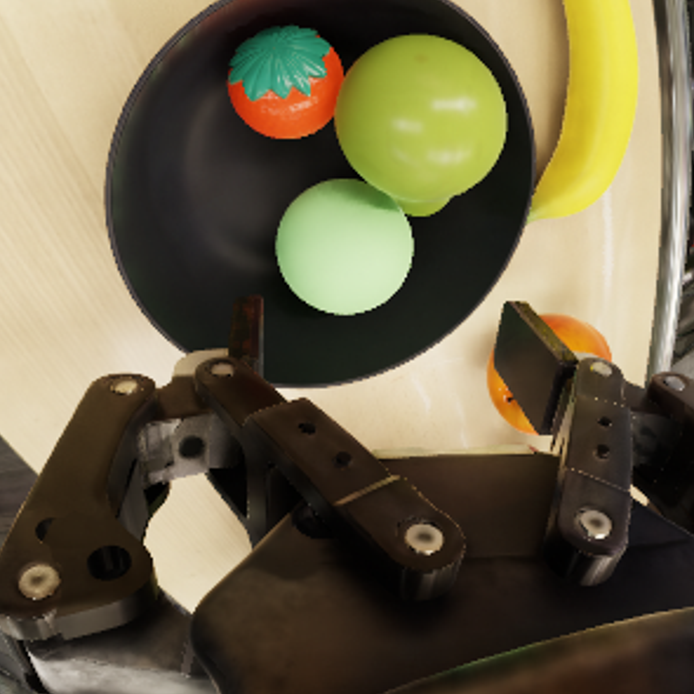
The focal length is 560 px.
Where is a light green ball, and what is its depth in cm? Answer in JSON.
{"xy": [330, 267], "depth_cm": 22.0}
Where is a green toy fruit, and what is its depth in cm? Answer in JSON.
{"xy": [424, 135], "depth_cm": 17.1}
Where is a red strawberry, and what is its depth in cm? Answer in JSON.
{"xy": [302, 78], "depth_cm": 17.9}
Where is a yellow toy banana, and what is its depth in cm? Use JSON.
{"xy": [570, 168], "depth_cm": 25.8}
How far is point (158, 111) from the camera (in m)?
0.197
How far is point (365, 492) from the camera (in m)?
0.075
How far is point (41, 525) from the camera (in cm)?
7.4
